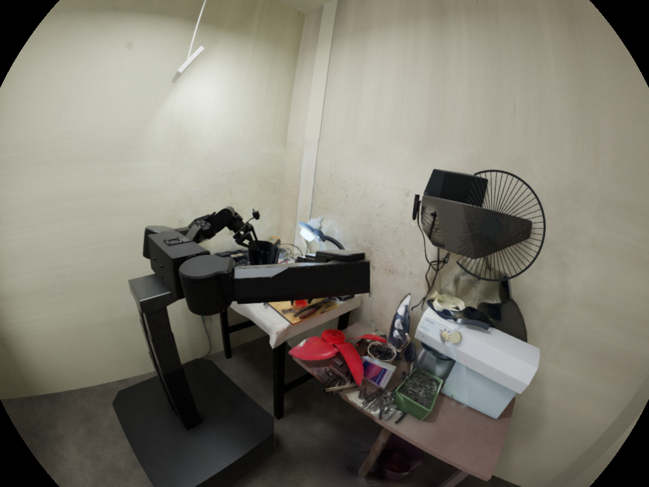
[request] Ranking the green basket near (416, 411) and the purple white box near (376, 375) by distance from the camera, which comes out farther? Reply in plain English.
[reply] Looks like the purple white box.
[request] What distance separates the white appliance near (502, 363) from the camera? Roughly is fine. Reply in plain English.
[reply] Estimated at 21 in.
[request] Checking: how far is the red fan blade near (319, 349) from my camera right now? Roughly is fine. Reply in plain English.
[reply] 34 in from the camera.
